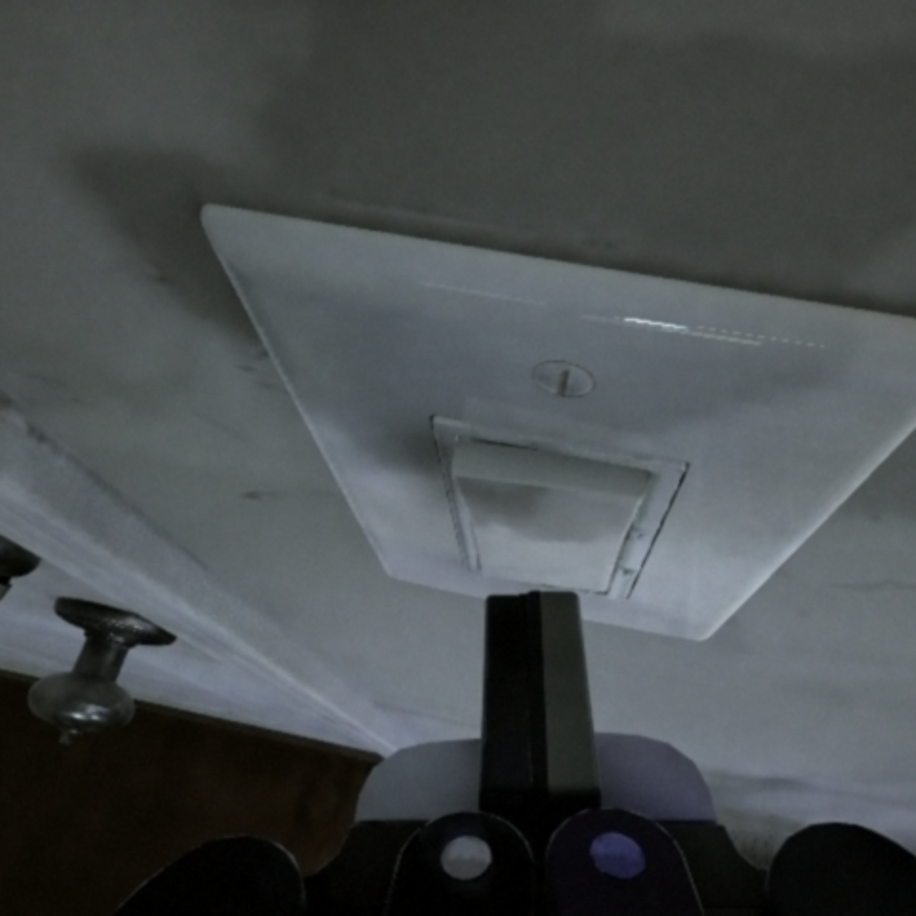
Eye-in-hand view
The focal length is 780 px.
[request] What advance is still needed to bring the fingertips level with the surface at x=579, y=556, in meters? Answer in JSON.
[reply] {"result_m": 0.027}
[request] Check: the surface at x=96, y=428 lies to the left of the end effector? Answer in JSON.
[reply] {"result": true}
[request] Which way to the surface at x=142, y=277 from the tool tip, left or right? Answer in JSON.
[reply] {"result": "left"}
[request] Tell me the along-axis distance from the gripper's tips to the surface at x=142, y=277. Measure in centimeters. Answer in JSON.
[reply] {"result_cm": 0.9}
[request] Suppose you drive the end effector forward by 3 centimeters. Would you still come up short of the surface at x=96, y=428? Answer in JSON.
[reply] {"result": true}
